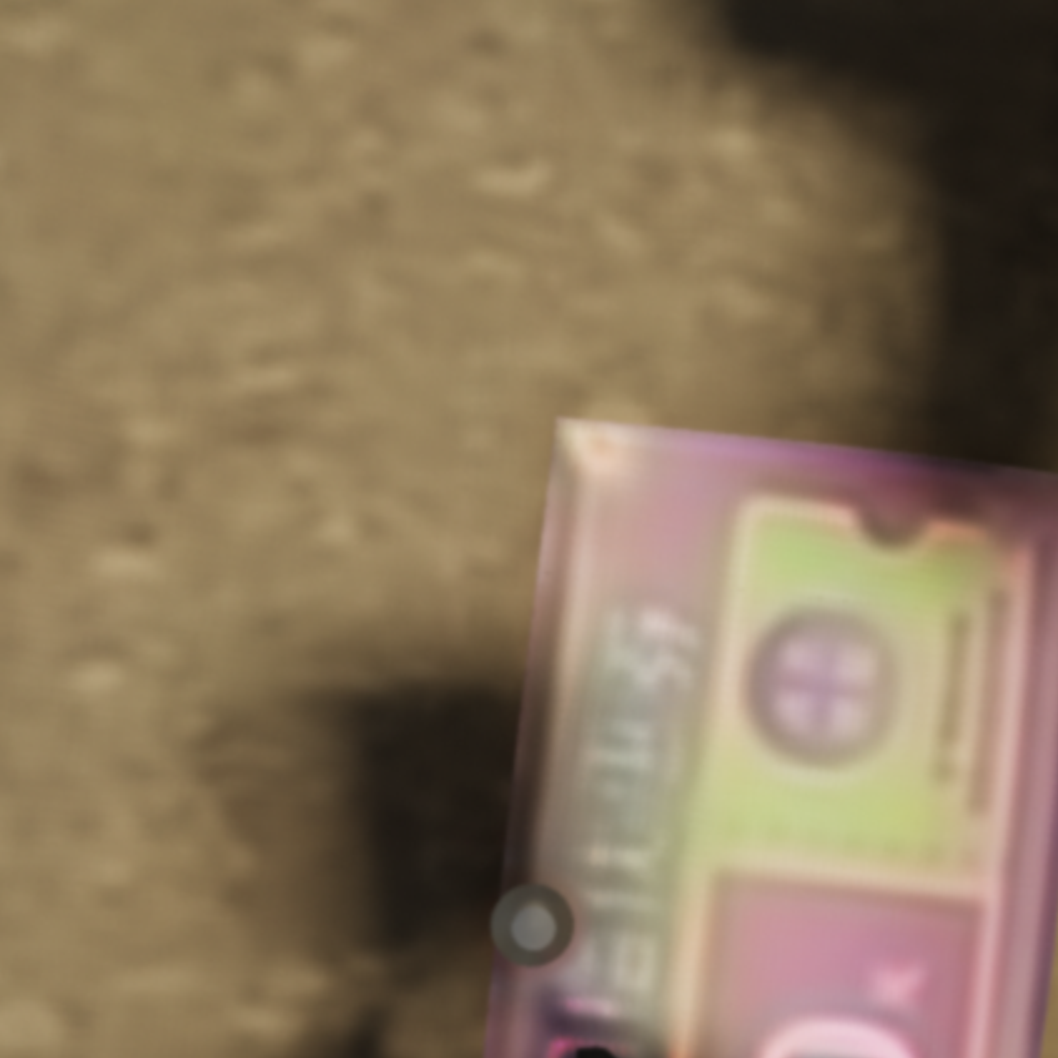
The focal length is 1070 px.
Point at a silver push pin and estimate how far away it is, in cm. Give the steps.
Pixel: (540, 926)
Edges: (532, 885), (532, 967)
Apparent size = 967 − 885 = 82 px
Physical size ≈ 1.0 cm
Depth = focal length × physical size ÷ apparent size = 1070 × 1.0 ÷ 82 = 13.0 cm
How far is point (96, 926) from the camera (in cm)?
13.8
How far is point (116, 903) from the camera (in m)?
0.138
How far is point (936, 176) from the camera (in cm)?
14.0
